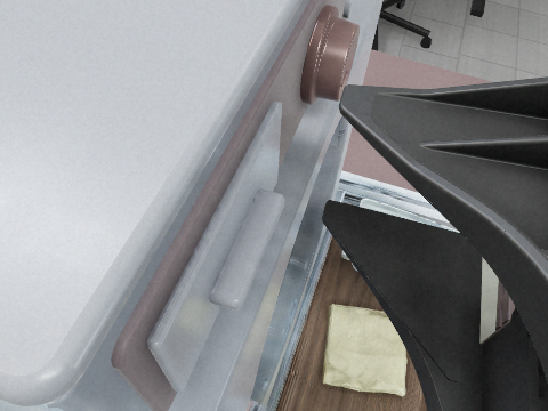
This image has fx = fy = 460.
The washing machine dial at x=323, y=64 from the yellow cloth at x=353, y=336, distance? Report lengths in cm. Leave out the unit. 43.8
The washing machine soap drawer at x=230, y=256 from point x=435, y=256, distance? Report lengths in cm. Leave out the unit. 10.2
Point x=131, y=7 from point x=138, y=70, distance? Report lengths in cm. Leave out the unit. 3.3
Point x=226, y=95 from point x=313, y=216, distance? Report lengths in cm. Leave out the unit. 39.9
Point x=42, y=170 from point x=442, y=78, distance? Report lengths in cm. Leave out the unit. 112.5
